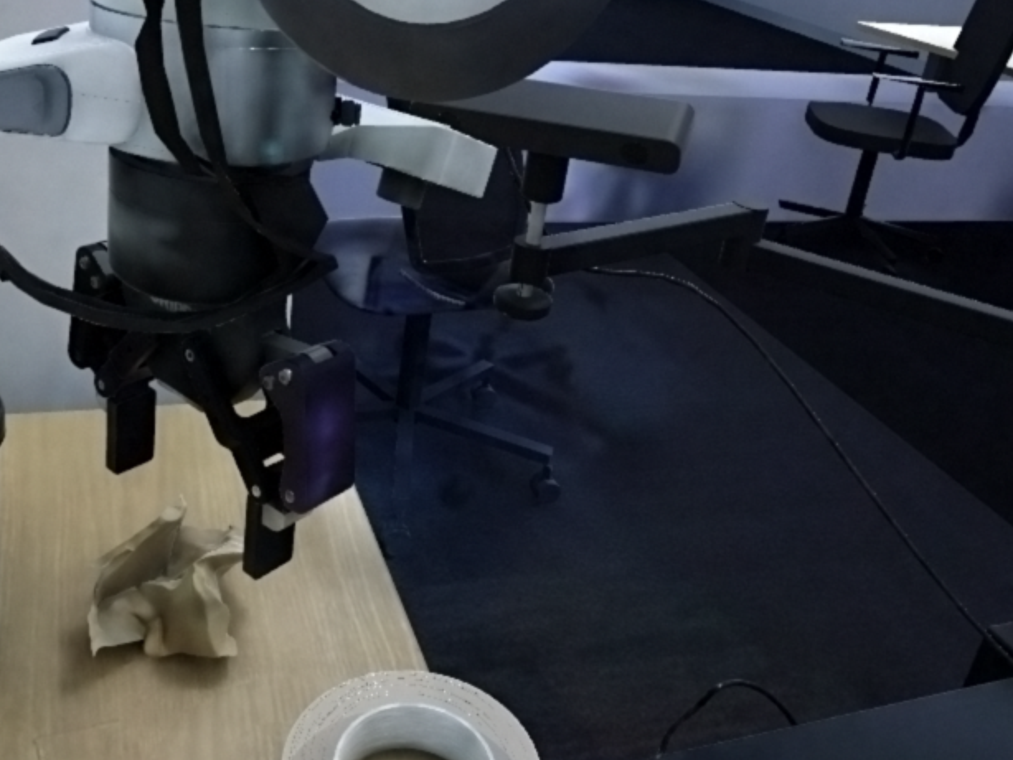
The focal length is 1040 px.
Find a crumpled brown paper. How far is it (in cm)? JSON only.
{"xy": [165, 614], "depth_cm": 61.0}
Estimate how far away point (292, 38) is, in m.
0.26
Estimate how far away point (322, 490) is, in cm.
37.7
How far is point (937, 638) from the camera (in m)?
1.92
